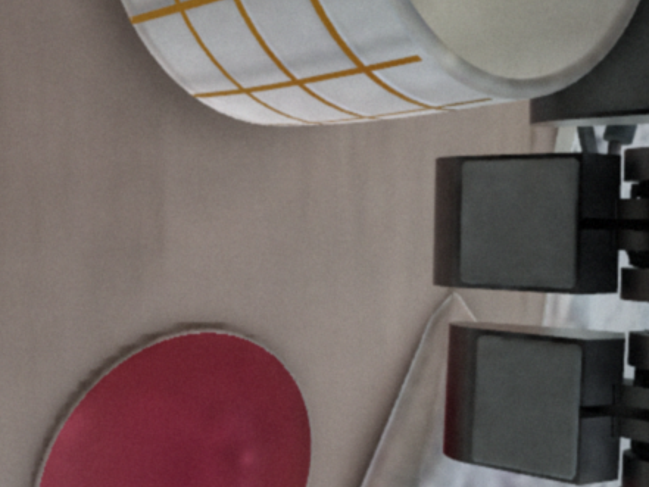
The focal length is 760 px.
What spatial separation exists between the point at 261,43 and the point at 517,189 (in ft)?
0.201

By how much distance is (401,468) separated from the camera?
0.842 feet

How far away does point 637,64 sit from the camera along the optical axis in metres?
0.165

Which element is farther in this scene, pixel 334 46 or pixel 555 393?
pixel 555 393

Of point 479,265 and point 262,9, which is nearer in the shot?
point 262,9

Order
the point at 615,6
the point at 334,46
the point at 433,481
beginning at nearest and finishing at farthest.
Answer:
1. the point at 334,46
2. the point at 615,6
3. the point at 433,481

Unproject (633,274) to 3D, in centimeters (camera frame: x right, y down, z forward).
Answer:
(6.2, 0.6, 16.1)

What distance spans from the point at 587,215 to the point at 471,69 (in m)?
0.050

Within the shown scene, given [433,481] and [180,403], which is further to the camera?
[433,481]

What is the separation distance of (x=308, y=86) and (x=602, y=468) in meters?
0.095

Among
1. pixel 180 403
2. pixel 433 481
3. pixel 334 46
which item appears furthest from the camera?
pixel 433 481

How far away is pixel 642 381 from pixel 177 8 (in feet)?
0.386

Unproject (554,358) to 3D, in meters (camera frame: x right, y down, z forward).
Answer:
(0.045, 0.022, 0.154)

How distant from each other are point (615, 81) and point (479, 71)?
5.5cm

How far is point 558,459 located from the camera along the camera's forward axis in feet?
0.504

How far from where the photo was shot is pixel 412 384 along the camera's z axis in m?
0.266

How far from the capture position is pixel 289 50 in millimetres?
135

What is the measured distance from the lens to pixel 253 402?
22.6 centimetres

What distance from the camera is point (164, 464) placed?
0.210 meters

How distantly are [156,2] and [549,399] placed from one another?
11.1 centimetres

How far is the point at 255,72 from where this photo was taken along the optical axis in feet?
0.484

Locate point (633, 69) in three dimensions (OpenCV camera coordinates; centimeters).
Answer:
(6.4, -3.6, 16.6)

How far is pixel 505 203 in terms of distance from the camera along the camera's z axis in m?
0.162
